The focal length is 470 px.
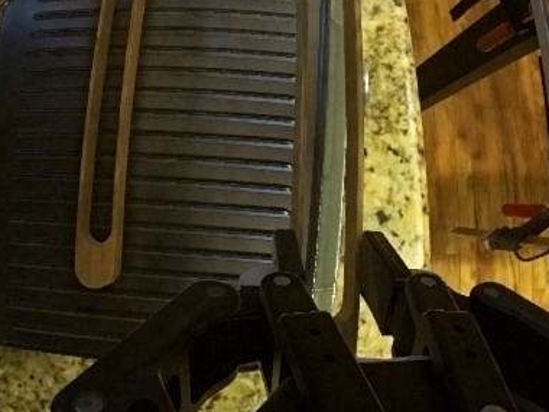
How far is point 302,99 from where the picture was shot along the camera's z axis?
0.543 feet

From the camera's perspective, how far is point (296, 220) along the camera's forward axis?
0.163 metres

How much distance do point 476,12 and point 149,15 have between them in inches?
56.38

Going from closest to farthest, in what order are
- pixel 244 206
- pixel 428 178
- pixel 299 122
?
1. pixel 299 122
2. pixel 244 206
3. pixel 428 178

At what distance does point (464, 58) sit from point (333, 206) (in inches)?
22.98

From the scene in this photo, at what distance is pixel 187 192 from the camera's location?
0.282 m

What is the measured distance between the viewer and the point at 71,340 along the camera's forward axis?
10.70 inches

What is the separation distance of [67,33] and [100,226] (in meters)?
0.134

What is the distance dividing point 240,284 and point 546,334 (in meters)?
0.084

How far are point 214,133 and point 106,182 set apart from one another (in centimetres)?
7.4

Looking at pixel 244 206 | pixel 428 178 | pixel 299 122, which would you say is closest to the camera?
pixel 299 122

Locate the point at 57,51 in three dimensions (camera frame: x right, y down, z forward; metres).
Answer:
(-0.142, -0.107, 0.277)

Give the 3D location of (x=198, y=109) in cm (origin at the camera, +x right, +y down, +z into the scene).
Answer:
(-4.6, -6.1, 28.5)

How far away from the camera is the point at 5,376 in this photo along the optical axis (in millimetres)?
343

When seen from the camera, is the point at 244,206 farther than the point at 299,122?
Yes

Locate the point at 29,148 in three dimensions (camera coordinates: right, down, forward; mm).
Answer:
(-159, -41, 275)

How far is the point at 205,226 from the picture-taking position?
28.1cm

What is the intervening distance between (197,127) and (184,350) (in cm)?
20.6

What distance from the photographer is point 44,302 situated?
0.891 feet

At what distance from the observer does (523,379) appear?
10.7cm

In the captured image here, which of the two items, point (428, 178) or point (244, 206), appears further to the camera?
point (428, 178)

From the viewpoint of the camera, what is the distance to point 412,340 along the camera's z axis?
125 mm
